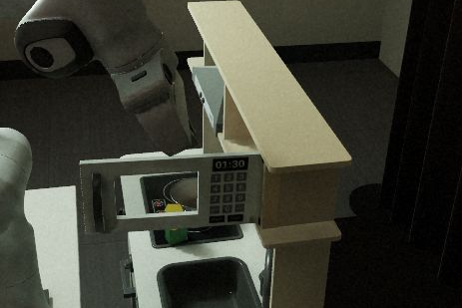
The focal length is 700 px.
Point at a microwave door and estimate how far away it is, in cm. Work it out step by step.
Pixel: (238, 185)
Edges: (83, 197), (262, 185)
Apparent size = √((262 - 83)² + (197 - 185)²) = 179 px
Actual size ≈ 26.0 cm
Distance = focal length × actual size / apparent size = 700 × 26.0 / 179 = 101.7 cm
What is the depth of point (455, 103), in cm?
207.4
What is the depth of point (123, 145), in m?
2.888
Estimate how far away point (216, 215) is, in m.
1.050
